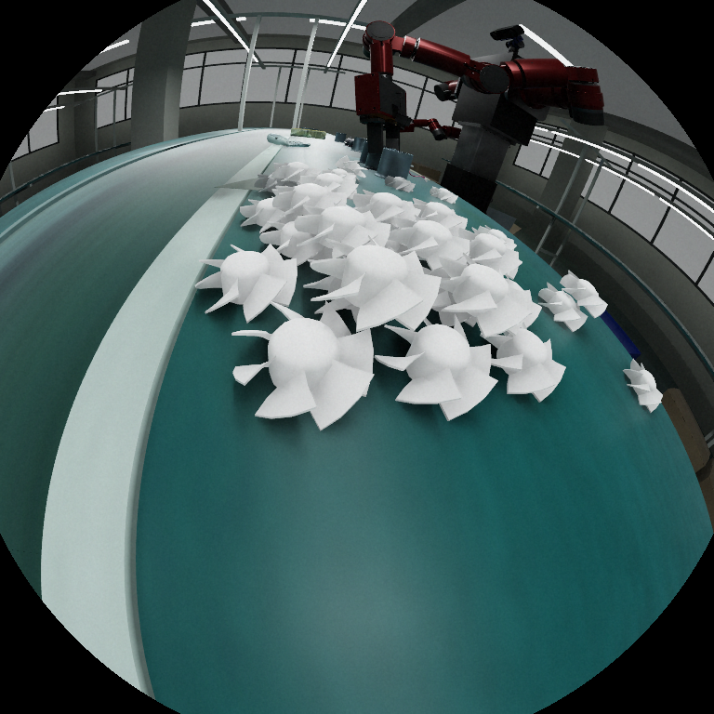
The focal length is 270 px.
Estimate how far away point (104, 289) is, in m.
0.103
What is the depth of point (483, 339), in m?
0.124
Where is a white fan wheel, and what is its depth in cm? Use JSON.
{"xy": [327, 362], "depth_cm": 7.6}
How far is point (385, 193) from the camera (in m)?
0.153
